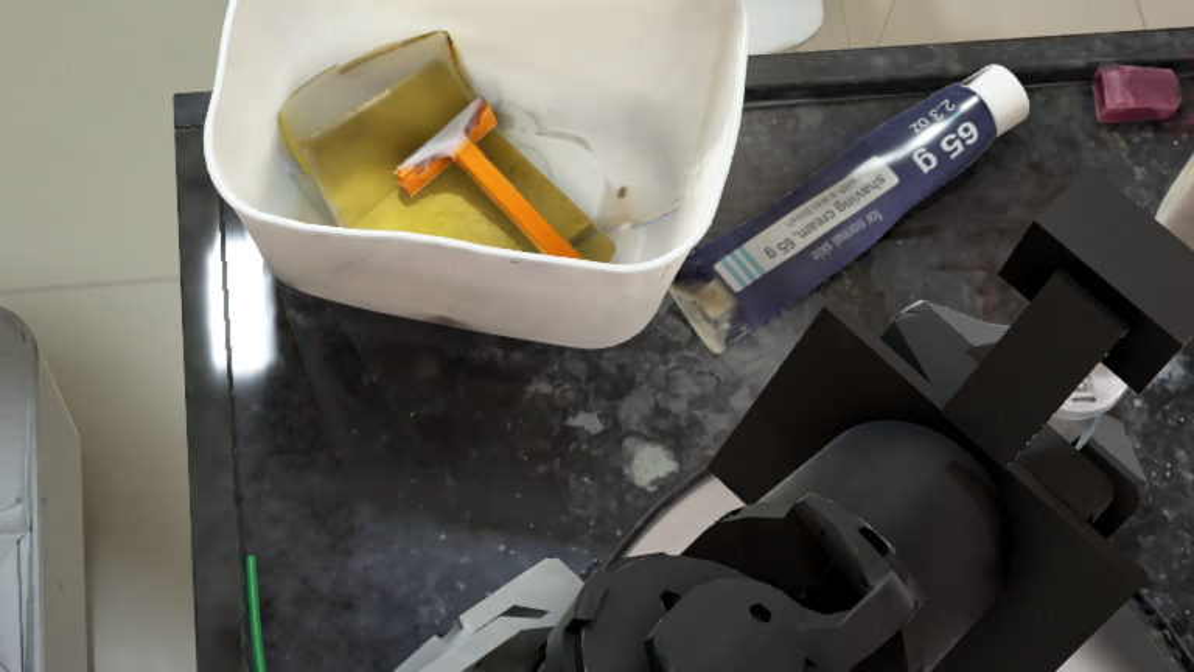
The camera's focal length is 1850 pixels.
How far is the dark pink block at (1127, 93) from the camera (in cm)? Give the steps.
Actual size ≈ 3.5 cm
Edge pixels: (1093, 93), (1180, 93)
Apparent size = 1180 - 1093 = 87 px
Depth = focal length * actual size / apparent size = 1850 * 3.5 / 87 = 74.4 cm
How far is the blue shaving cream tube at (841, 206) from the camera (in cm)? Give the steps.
Actual size ≈ 15.3 cm
Edge pixels: (685, 318), (986, 104)
Apparent size = sqrt((986 - 685)^2 + (318 - 104)^2) = 369 px
Depth = focal length * actual size / apparent size = 1850 * 15.3 / 369 = 76.7 cm
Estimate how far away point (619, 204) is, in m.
0.735
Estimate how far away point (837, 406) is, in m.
0.474
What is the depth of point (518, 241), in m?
0.720
